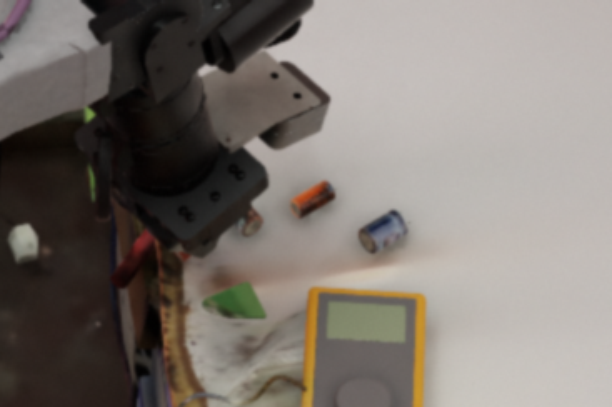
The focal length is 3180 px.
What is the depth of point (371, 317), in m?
1.868
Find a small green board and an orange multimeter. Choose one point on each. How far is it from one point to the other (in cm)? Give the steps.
Small green board: at (240, 296), depth ≈ 191.0 cm
Orange multimeter: at (366, 344), depth ≈ 185.7 cm
Offset across the image ≈ 7.8 cm
Depth offset = 191.0 − 185.7 = 5.3 cm
Total distance = √(offset across the image² + depth offset²) = √(7.8² + 5.3²) = 9.4 cm
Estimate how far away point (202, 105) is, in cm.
176.1
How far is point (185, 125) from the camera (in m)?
1.750
